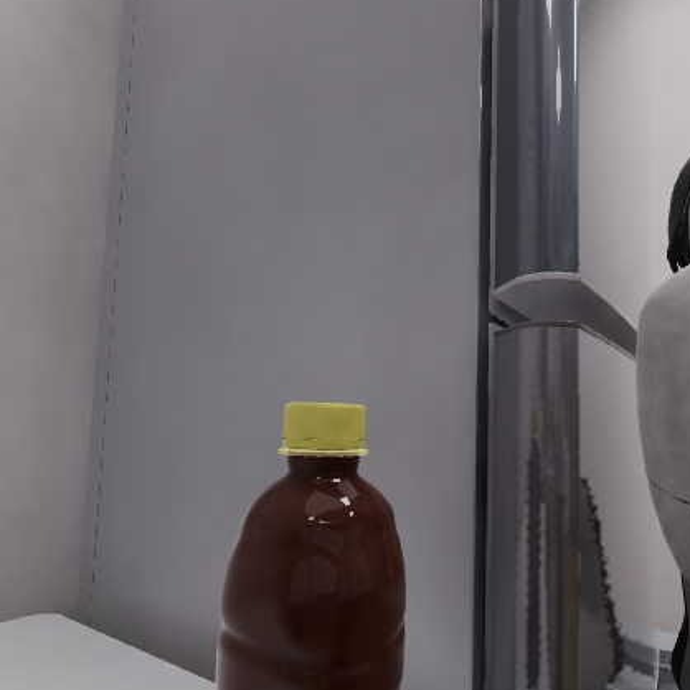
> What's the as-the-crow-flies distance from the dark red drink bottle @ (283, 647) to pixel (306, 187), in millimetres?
Straight line: 378 millimetres.
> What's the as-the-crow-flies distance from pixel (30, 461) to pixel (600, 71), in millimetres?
Straight line: 673 millimetres.
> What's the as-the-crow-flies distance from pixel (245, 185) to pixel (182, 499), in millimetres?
Straight line: 315 millimetres.
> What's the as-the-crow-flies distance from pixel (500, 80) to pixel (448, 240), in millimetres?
Straight line: 113 millimetres.
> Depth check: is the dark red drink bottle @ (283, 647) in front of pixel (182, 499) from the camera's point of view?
Yes
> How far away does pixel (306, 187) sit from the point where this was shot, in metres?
It's about 0.439 metres away.
